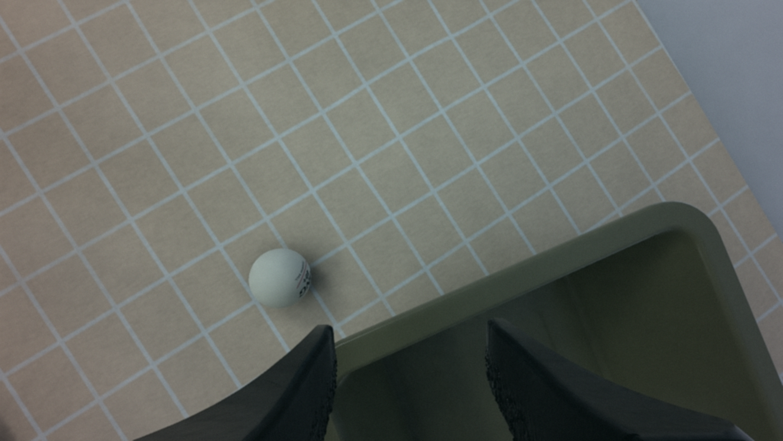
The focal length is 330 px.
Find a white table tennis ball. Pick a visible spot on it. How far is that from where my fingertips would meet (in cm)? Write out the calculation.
Where the fingertips would meet: at (411, 343), depth: about 12.2 cm
White table tennis ball: at (282, 285), depth: about 20.4 cm
Forward = object depth - fingertip depth = 20.4 - 12.2 = 8.2 cm
Right of the fingertips: about -7.6 cm
Down from the fingertips: about -0.5 cm
Distance = sqrt(forward^2 + right^2 + down^2) = sqrt(8.2^2 + (-7.6)^2 + (-0.5)^2) = 11.2 cm
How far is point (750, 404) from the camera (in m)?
0.184
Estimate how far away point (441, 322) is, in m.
0.161
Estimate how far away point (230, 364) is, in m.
0.234
